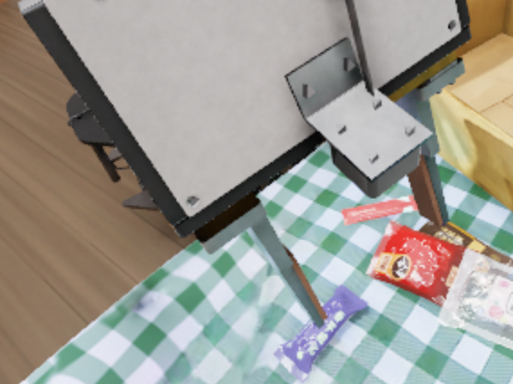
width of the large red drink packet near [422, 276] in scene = 9.3 centimetres
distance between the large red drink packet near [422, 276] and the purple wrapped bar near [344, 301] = 9.0 centimetres
